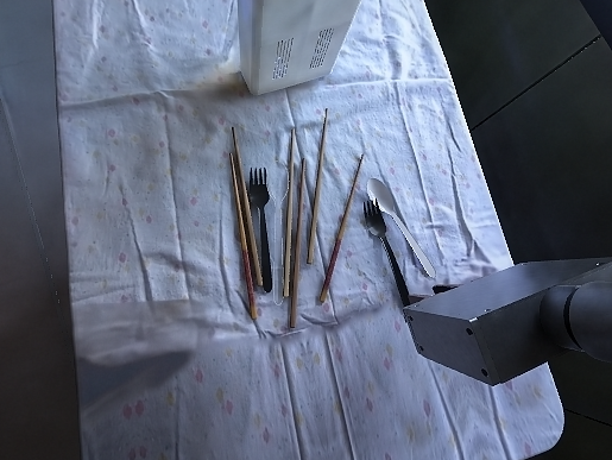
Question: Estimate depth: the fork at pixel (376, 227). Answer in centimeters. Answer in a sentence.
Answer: Judging by eye, the fork at pixel (376, 227) is 43.7 cm from the camera.

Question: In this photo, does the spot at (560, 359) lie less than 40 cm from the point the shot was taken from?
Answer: No.

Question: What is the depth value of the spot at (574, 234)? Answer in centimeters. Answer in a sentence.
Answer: Seen from the camera, the spot at (574, 234) lies at a depth of 73.5 cm.

